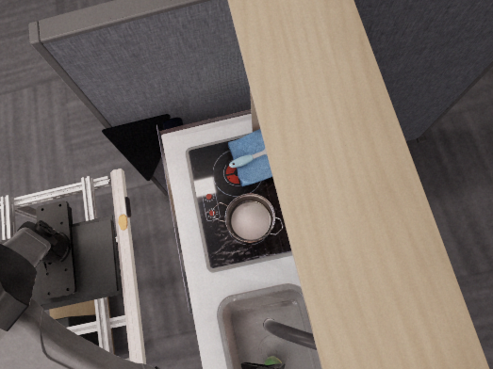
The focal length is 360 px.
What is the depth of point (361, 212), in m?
0.287
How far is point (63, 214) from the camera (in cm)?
75.5
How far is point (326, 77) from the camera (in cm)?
31.8
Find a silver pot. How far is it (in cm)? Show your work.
Pixel: (245, 217)
Opposite edges: (226, 226), (274, 209)
Span in pixels = √((274 - 226)² + (226 - 209)²) = 51 px
True span ≈ 10.0 cm
Depth = focal length × true span / span in pixels = 360 × 10.0 / 51 = 70.6 cm
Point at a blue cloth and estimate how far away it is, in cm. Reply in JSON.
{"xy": [254, 168], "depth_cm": 75.2}
